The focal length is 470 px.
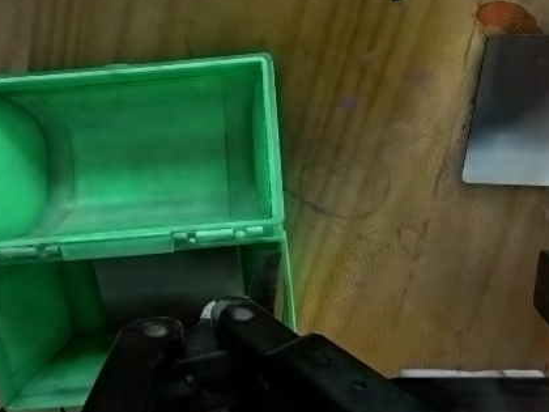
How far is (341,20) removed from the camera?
225 millimetres

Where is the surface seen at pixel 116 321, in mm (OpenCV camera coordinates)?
(-85, 63, 269)

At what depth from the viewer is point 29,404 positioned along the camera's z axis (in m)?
0.236

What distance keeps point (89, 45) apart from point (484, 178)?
0.213 m

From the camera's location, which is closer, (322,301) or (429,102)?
(429,102)

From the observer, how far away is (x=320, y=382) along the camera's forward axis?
83 mm

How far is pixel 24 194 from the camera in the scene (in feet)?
0.787

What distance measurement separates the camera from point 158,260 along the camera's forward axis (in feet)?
0.838

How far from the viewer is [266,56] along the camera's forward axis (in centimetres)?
20.6

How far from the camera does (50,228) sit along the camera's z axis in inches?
9.44

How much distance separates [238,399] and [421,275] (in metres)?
0.179

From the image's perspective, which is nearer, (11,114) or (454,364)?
(11,114)

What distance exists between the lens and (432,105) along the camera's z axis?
0.770 ft

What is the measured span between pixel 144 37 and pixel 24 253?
4.48 inches

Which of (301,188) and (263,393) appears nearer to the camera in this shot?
(263,393)

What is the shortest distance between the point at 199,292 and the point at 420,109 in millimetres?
152

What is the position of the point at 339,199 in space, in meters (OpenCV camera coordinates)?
(0.036, -0.004, 0.254)
